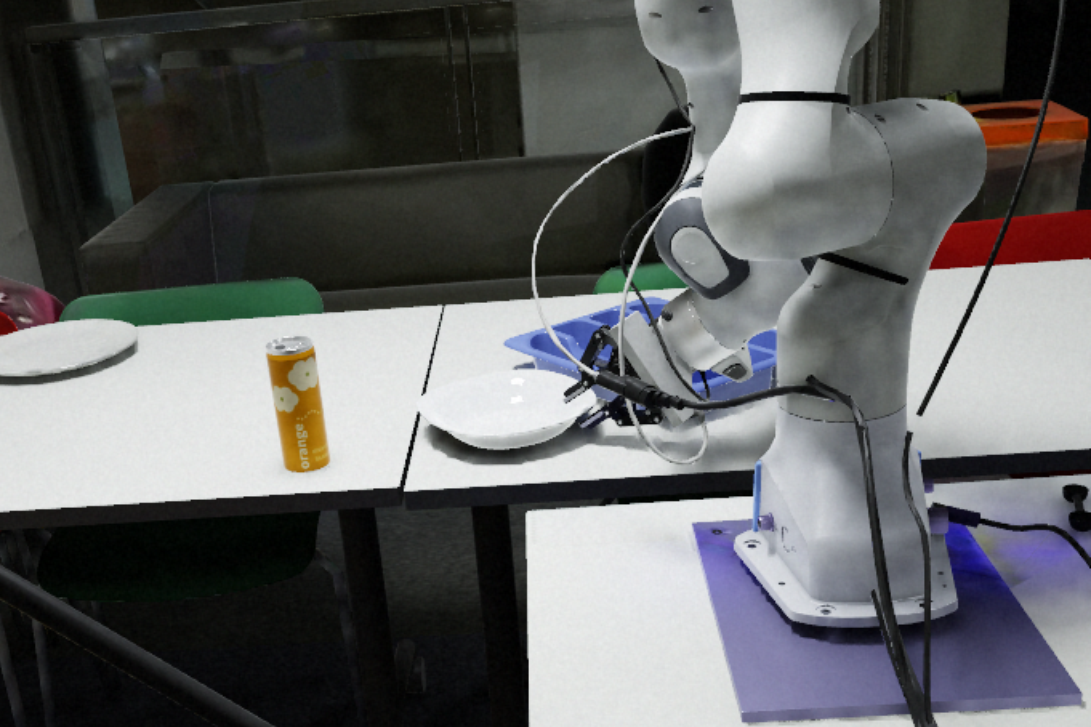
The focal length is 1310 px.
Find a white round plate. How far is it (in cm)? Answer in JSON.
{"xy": [20, 349], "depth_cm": 213.7}
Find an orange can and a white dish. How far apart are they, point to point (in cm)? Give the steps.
Orange can: pixel (301, 391), depth ≈ 153.6 cm
White dish: pixel (540, 415), depth ≈ 167.5 cm
Difference across the image ≈ 28.7 cm
Depth difference = 167.5 − 153.6 = 13.9 cm
Total distance = √(difference across the image² + depth difference²) = √(28.7² + 13.9²) = 31.9 cm
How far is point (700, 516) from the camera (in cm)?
133.3
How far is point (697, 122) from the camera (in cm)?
141.6
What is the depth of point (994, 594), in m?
1.12
